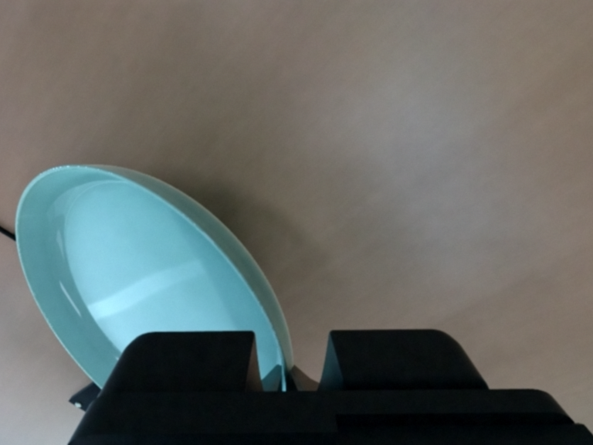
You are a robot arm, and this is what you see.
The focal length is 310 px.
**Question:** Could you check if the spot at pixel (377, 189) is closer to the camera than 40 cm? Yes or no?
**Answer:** Yes.

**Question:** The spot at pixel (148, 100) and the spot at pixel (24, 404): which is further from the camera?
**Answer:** The spot at pixel (24, 404).

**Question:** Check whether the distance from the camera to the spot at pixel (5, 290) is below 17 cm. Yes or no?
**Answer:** No.

